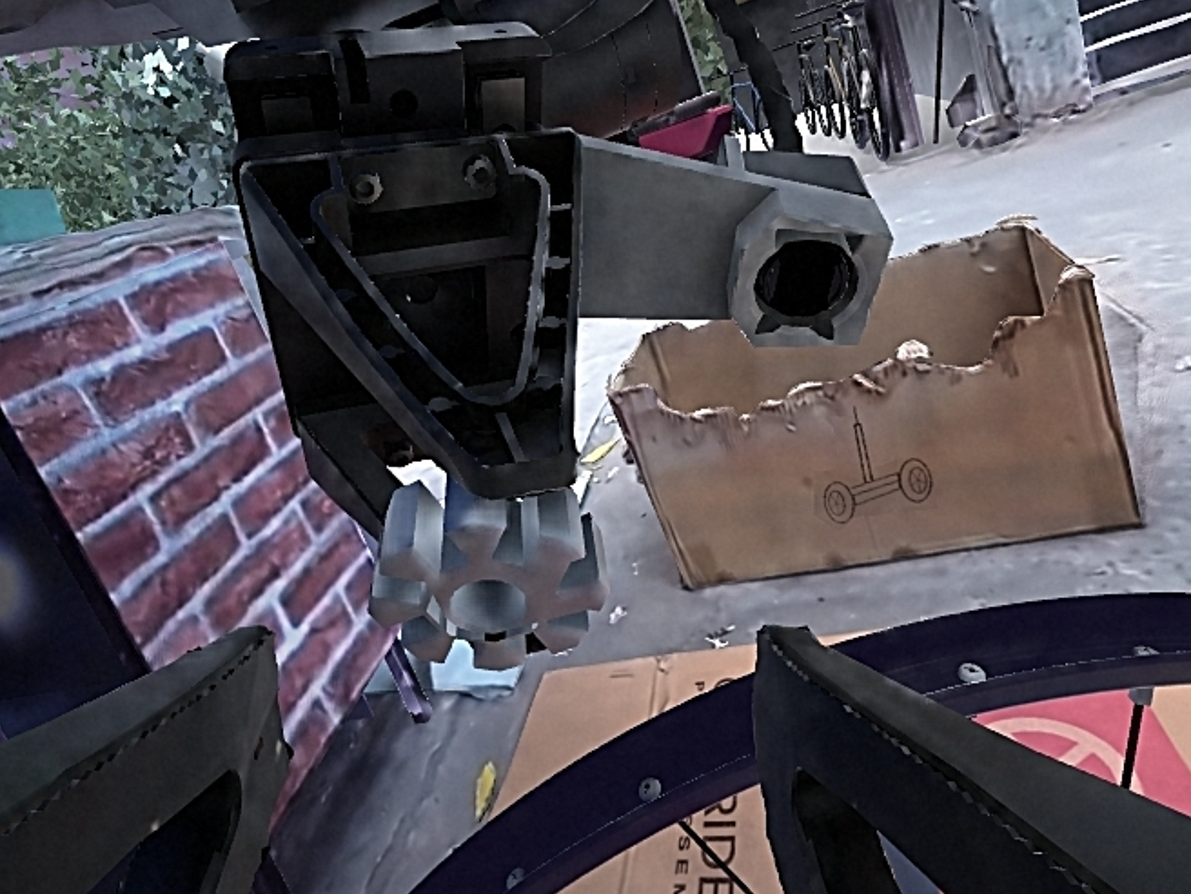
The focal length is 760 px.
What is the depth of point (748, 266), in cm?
16.8
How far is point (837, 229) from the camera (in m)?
0.159
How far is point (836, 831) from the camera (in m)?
0.066
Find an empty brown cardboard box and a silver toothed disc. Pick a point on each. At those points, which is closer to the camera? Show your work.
Empty brown cardboard box: pixel (779, 475), depth ≈ 112.7 cm
Silver toothed disc: pixel (462, 576), depth ≈ 9.7 cm
Comparison: 9.7 < 112.7
Closer: silver toothed disc
